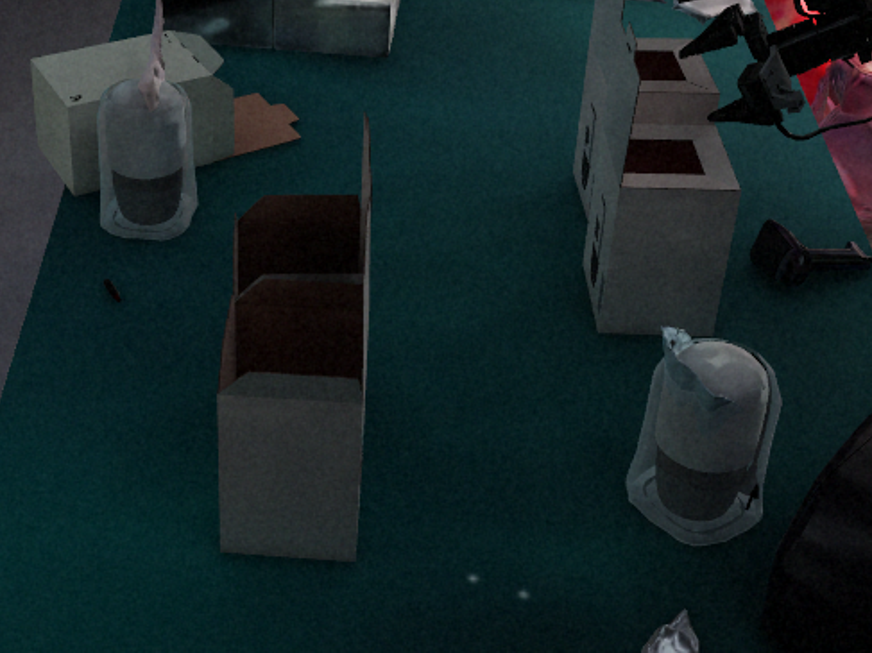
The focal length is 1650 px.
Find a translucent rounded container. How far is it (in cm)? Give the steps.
Position in the image: (147, 197)
Opposite edges: (97, 117), (191, 114)
Apparent size = sqrt((191 - 97)**2 + (117 - 114)**2) = 94 px
Real size ~ 13.1 cm
Depth = focal length * real size / apparent size = 1650 * 13.1 / 94 = 229.9 cm
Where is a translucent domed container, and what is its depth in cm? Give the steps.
Position in the image: (699, 449)
Opposite edges: (683, 543), (730, 341)
Apparent size = sqrt((730 - 683)**2 + (543 - 341)**2) = 207 px
Real size ~ 23.5 cm
Depth = focal length * real size / apparent size = 1650 * 23.5 / 207 = 187.3 cm
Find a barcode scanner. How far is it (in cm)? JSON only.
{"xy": [786, 267], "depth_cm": 225.1}
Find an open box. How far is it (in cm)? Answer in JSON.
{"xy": [666, 186], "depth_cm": 206.1}
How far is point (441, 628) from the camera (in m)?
1.754
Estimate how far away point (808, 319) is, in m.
2.219
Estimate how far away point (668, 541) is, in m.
1.867
